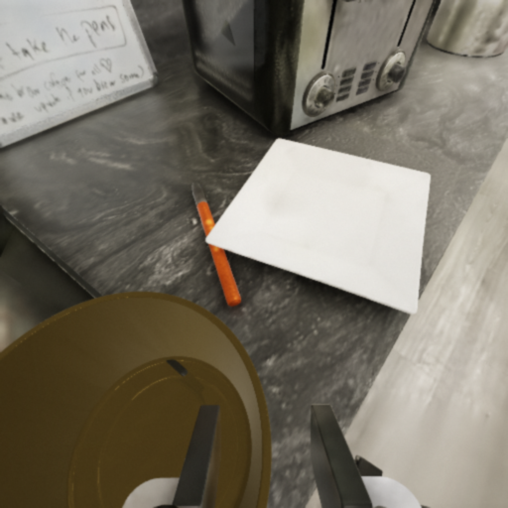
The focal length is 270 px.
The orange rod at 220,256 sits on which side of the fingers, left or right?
left
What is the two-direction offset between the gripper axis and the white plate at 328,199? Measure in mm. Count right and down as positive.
[+76, -108]
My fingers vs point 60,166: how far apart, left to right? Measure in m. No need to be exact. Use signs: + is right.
-0.25
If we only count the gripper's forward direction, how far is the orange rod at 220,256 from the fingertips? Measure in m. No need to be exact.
0.14
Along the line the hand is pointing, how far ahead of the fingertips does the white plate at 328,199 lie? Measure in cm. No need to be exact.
20
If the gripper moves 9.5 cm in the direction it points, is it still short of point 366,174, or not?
Yes.
